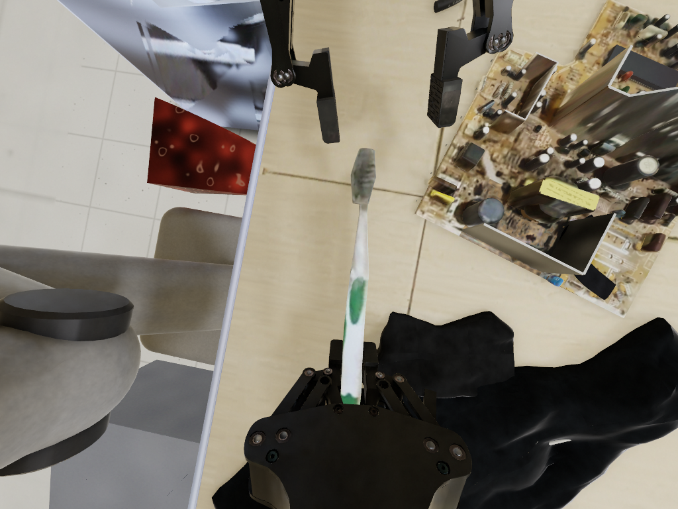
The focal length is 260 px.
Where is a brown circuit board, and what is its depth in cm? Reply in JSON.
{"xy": [553, 156], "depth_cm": 24.1}
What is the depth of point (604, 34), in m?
0.240
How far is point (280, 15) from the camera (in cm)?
9.2
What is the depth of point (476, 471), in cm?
21.3
